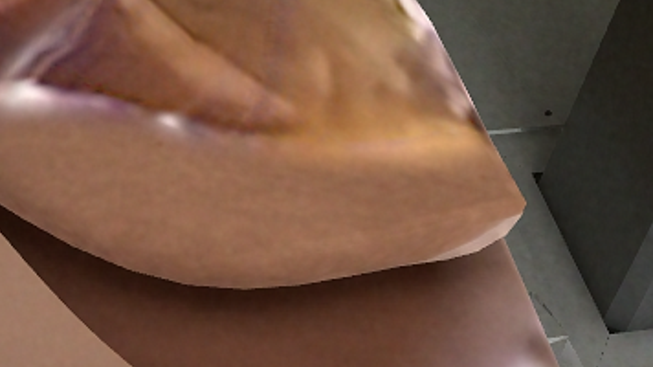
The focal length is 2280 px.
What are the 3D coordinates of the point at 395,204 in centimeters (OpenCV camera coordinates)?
(1.8, 0.5, 59.6)

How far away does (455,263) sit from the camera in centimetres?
62.5

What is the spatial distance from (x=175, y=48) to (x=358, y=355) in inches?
3.83

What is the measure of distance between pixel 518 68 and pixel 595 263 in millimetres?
170

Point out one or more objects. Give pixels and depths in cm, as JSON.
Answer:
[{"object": "small wrapped food", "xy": [123, 30], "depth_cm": 61.3}]

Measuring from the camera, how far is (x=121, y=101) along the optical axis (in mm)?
596

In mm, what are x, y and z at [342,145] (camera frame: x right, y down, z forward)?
(4, -10, 609)

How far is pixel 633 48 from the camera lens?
1.250 metres

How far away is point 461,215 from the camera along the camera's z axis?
0.596 m

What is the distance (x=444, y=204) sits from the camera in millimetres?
597

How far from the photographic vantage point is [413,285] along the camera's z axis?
617 millimetres

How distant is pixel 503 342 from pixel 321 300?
5.0 centimetres

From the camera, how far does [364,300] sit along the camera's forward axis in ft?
1.998

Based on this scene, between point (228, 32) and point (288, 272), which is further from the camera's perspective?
point (228, 32)

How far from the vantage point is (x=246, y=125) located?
607 mm

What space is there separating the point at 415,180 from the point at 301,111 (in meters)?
0.037
